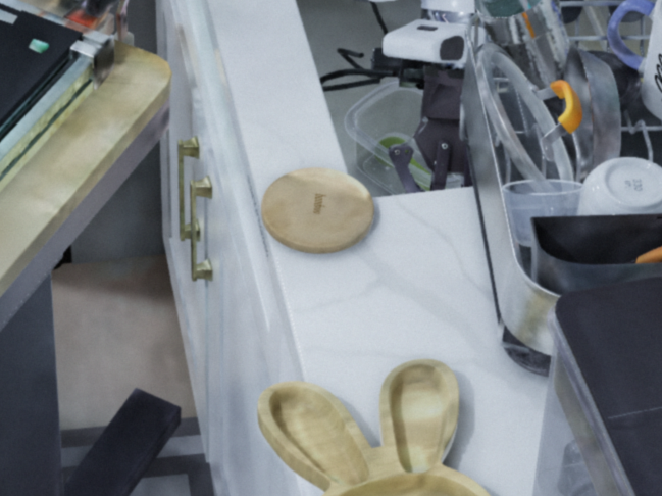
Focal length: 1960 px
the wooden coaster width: 0.1 m
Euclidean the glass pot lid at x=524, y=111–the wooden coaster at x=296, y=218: 0.2 m
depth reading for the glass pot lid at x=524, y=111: 1.6 m
